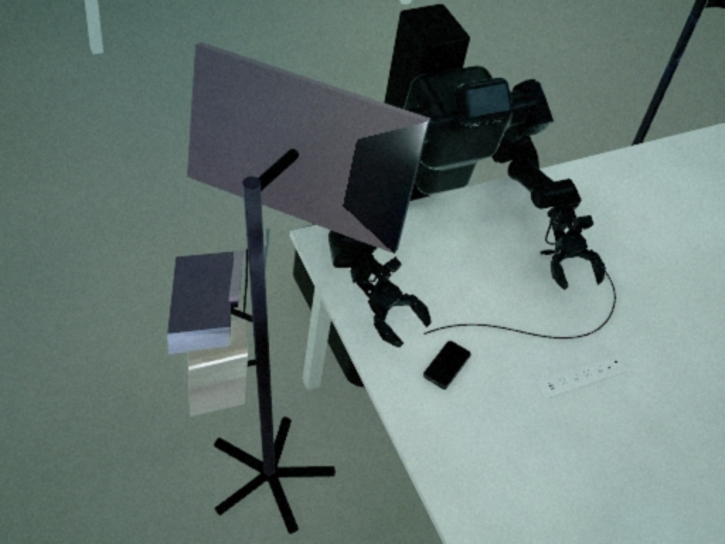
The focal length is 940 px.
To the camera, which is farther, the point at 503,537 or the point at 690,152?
the point at 690,152

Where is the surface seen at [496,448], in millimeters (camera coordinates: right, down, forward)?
(357, 471, 2523)

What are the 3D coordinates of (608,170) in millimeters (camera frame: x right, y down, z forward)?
(855, -352, 3289)

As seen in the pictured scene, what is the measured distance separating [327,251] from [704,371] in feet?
3.847

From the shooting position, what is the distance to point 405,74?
2.822 m

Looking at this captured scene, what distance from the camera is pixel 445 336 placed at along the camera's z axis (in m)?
2.741

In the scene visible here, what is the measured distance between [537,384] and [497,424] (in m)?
0.187

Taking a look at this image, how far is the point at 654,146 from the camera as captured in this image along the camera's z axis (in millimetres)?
3403

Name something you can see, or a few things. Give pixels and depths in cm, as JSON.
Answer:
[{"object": "black smartphone", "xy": [453, 360], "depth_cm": 267.1}, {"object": "white usb socket panel", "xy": [594, 369], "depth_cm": 272.7}]

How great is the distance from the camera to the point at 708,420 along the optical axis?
8.749 feet

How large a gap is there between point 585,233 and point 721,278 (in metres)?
0.451

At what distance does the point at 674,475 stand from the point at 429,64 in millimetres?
1325

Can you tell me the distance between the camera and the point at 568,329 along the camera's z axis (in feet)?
9.232

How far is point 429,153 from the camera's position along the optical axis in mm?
2707

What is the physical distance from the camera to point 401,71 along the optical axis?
9.327 ft

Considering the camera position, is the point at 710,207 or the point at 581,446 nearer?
the point at 581,446

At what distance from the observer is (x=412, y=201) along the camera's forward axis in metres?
3.074

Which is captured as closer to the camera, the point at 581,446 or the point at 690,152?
the point at 581,446
